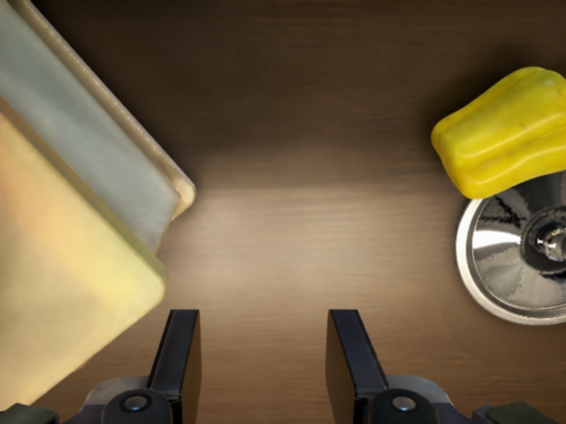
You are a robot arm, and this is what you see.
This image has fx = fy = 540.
- Is the yellow bell pepper at x=538, y=124 within a radius of 20 cm around the gripper fingertips? (Y/N)
- Y
- remaining TCP advance to the spot at x=190, y=276? Answer in cm.
- It's 13.5 cm.
- Q: how far are the fingertips from the spot at x=433, y=249? Answer in cm.
- approx 16.5 cm
- Identify whether the spot at x=190, y=276 is left or right of the gripper in the image.
- For the spot at x=190, y=276, it's left.
- Checking: how far is the spot at x=108, y=229 from my camera right now? Answer in cm.
- I'd estimate 15.7 cm.
- Operator question: how far should I jog the arm left/right and up/down to center on the spot at x=108, y=229? Answer in cm.
- Slide 4.5 cm left and 2.5 cm up.
